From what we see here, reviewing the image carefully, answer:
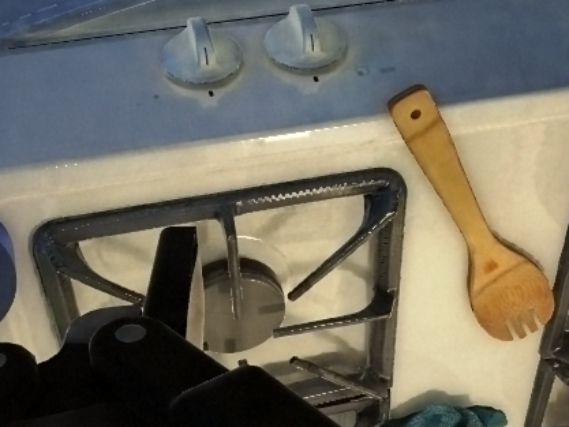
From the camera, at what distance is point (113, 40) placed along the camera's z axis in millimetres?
610

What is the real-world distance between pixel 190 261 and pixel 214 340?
0.524 metres

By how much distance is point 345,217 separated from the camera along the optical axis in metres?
0.652

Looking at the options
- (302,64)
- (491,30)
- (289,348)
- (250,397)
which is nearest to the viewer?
(250,397)

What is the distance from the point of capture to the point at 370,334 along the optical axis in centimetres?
70.3

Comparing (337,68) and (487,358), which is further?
(487,358)

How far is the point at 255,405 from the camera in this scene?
94 millimetres

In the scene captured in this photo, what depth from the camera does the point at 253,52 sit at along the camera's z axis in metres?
0.604

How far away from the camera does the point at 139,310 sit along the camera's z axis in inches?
5.20

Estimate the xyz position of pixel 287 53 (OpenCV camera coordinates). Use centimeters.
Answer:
(0.2, -11.1, 58.5)

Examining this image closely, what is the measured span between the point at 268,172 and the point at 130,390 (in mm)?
472

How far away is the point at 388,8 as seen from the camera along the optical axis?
64.3cm

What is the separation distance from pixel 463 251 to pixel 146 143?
0.271 metres

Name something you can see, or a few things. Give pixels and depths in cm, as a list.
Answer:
- wooden spoon [504,277]: 68.1 cm

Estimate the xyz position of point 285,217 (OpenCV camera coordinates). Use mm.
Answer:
(1, 3, 641)

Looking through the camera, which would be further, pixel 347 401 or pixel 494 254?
pixel 347 401

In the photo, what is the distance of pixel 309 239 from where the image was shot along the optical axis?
2.164ft

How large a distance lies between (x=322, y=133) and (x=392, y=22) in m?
0.126
